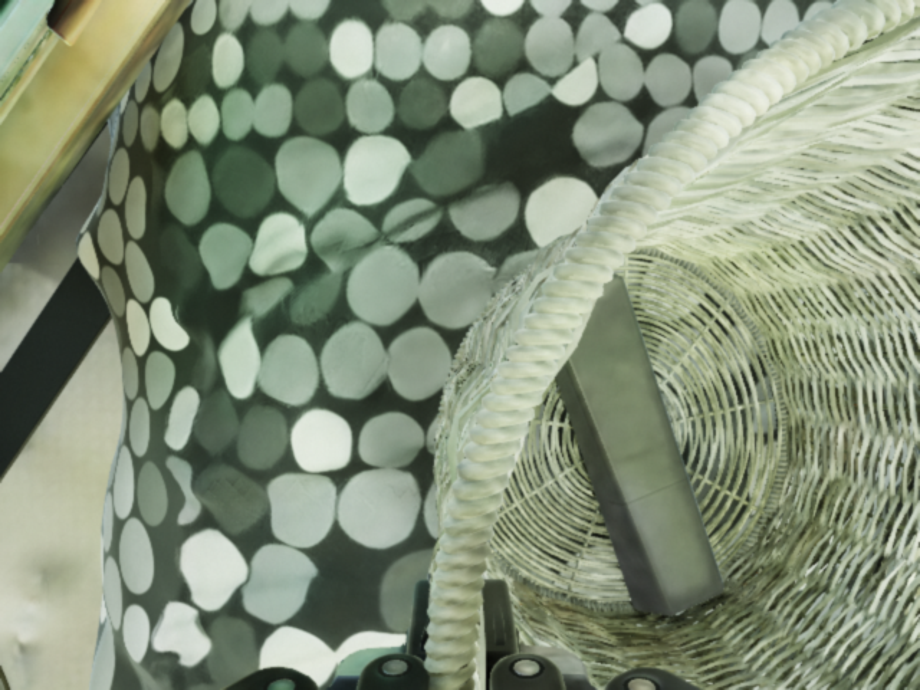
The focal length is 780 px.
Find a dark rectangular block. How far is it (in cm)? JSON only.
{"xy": [660, 512], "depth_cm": 38.9}
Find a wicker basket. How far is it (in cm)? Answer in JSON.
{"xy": [782, 109], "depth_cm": 16.2}
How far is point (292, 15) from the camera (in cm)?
45.2
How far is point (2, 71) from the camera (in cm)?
39.9
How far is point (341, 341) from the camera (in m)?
0.46
